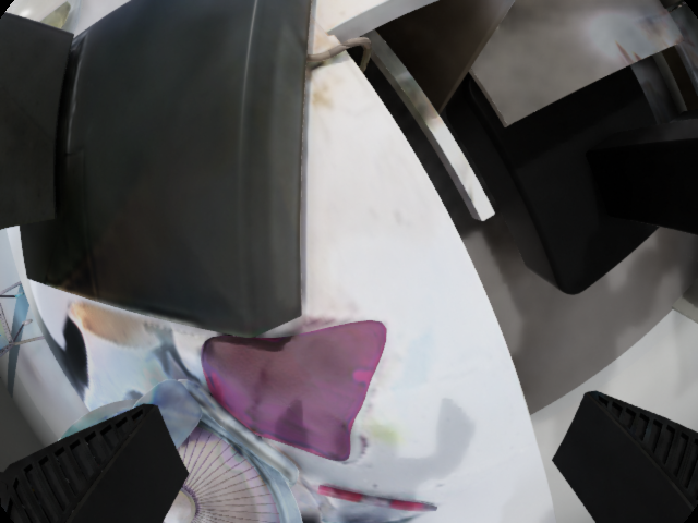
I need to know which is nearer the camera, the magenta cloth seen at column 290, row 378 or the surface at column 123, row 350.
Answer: The magenta cloth seen at column 290, row 378
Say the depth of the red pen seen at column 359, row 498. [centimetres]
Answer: 25.2 centimetres
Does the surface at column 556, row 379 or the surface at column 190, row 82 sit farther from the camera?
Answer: The surface at column 556, row 379
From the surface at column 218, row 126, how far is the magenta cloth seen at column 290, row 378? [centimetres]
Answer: 18.9 centimetres
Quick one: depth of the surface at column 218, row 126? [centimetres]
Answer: 13.4 centimetres
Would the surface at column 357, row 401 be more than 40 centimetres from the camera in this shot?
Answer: No
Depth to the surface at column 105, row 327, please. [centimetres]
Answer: 26.0 centimetres
